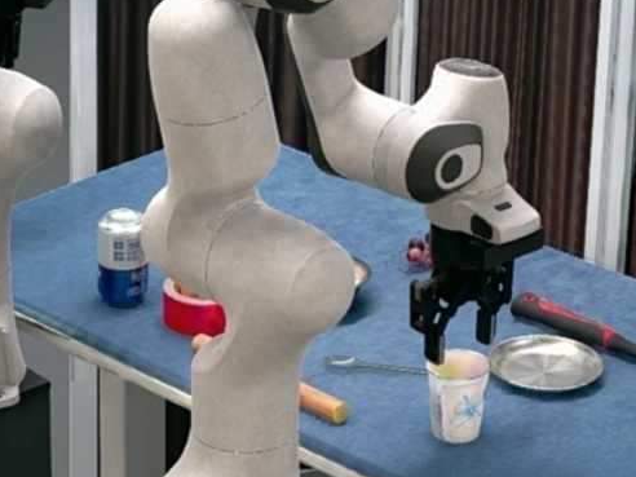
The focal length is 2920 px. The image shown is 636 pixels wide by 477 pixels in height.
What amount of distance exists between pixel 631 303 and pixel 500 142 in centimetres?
55.6

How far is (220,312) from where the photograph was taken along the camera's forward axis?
3.486 meters

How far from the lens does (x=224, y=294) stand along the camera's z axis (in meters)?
2.872

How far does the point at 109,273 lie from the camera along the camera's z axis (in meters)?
3.541

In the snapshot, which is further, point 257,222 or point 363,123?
point 363,123

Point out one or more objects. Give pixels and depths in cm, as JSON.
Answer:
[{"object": "spoon", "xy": [340, 362], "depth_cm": 343.7}, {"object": "stick", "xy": [321, 401], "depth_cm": 330.8}, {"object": "white paper cup", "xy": [460, 393], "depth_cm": 323.6}, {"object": "silver metal plate", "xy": [526, 358], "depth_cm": 345.9}]

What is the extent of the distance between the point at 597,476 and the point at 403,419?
244 mm

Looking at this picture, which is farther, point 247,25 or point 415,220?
point 415,220

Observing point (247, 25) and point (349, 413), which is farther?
point (349, 413)

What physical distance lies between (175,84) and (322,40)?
213 mm

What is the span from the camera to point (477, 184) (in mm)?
3121

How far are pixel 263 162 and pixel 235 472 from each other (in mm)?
343

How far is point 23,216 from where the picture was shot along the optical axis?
3801 mm

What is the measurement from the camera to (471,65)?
3.111 m

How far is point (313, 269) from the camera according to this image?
2816 millimetres

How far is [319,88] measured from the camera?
120.03 inches

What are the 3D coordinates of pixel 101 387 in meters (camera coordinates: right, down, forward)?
(-0.291, 0.200, 3.939)

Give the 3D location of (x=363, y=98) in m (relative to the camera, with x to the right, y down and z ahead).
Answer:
(0.049, -0.148, 3.096)
